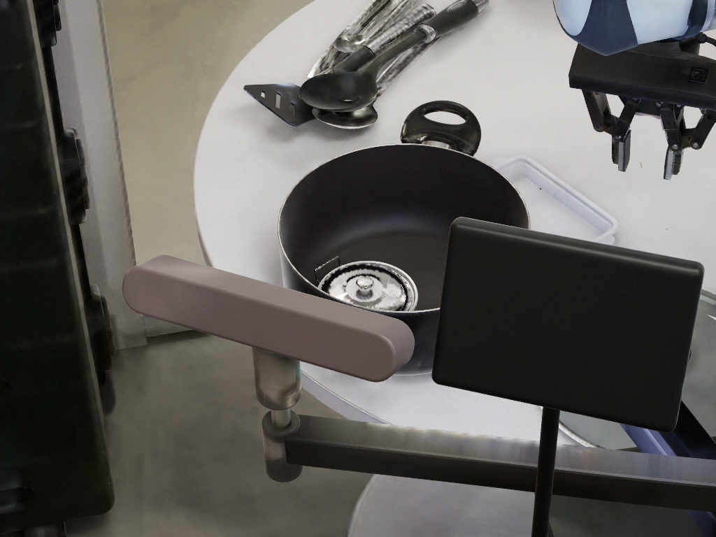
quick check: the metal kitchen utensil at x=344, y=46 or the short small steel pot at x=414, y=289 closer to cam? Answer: The short small steel pot
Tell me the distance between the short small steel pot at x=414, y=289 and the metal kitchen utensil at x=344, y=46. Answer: About 0.45m
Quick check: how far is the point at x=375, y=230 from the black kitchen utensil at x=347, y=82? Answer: About 0.25m
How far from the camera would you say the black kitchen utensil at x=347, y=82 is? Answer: About 1.98m
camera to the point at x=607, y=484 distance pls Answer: About 1.03m
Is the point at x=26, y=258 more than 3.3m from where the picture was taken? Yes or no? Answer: No
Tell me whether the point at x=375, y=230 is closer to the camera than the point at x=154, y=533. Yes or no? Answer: Yes
